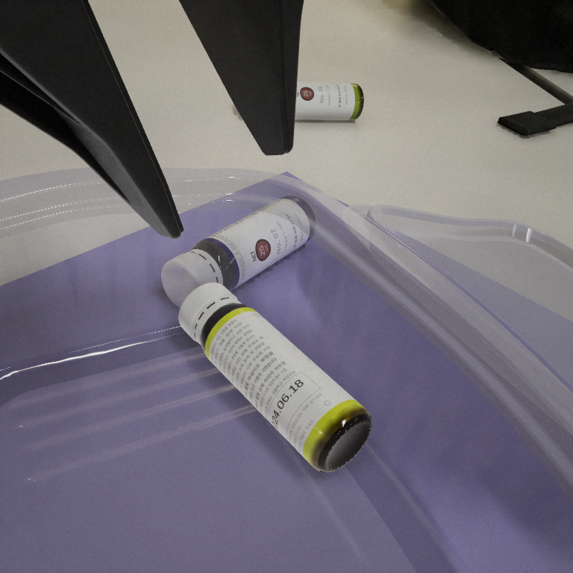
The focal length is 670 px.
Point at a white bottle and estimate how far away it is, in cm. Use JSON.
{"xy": [319, 424], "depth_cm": 19.6}
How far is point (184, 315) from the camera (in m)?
0.24
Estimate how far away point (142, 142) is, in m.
0.12
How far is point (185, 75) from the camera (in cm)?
48.0
